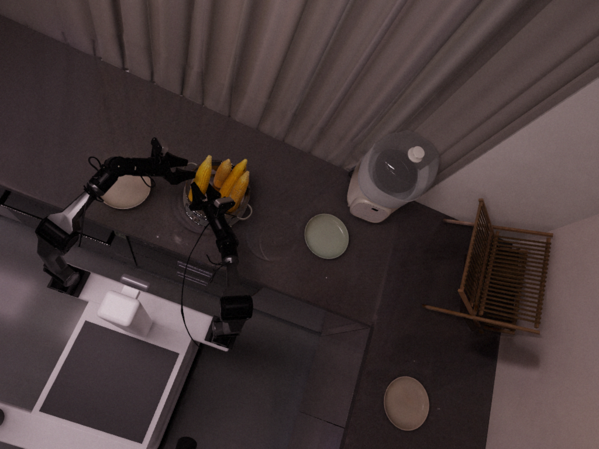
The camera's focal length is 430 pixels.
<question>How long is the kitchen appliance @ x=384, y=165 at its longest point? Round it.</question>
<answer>0.4 meters.</answer>
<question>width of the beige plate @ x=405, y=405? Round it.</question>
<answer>0.2 meters.</answer>
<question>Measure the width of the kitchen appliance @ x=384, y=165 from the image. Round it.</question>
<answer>0.3 meters.</answer>
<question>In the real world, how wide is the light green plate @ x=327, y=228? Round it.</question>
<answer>0.2 meters.</answer>
